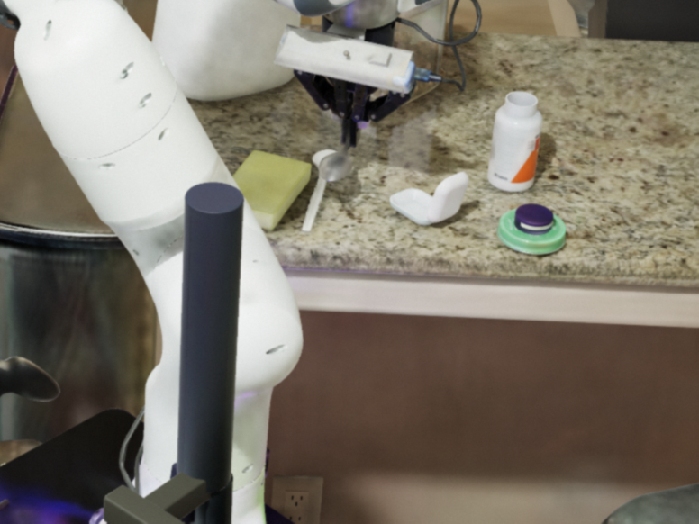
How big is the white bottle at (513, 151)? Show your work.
Real size ≈ 10.9 cm
Endpoints: (508, 191), (522, 91)
Size in the image = √((522 − 508)² + (191 − 91)²) = 101 px
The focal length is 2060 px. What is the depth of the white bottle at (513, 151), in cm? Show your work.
Depth = focal length × real size / size in the image = 2060 × 10.9 / 101 = 222.3 cm
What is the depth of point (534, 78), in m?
2.462
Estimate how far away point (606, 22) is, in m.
2.626
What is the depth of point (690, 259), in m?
2.143
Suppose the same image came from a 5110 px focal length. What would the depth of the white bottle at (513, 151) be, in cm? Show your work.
Depth = focal length × real size / size in the image = 5110 × 10.9 / 101 = 551.5 cm
